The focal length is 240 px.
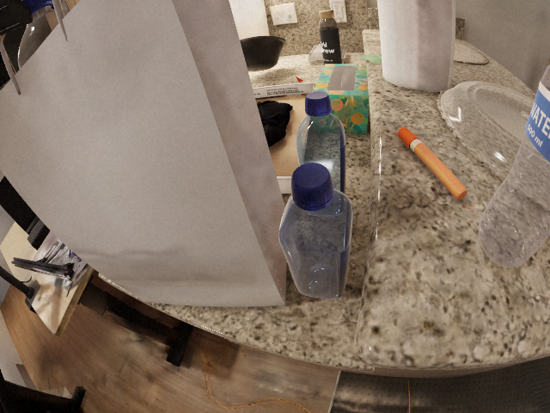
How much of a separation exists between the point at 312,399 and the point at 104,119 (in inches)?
44.90

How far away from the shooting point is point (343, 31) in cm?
86.0

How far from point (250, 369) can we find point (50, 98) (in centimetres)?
117.2

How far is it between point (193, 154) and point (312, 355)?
0.801 feet

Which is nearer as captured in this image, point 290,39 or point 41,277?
point 41,277

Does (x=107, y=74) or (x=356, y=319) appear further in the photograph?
(x=356, y=319)

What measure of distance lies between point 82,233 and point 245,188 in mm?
175

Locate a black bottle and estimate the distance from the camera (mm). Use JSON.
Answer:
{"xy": [331, 54], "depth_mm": 731}

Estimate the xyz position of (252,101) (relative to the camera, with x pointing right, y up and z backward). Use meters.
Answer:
(-0.022, 0.101, -0.219)

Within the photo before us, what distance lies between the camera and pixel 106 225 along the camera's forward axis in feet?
0.572

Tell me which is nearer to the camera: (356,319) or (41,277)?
(356,319)

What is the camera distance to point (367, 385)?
2.572ft

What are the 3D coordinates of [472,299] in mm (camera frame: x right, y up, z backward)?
(154, -73, -134)

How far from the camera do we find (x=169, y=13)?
7.1 cm

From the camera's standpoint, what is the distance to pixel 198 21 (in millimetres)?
136

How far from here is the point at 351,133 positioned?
19.23 inches

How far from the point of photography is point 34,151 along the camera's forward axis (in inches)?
4.88

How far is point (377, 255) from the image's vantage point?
18.4 cm

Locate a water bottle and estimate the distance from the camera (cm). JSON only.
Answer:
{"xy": [326, 259], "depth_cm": 19.1}
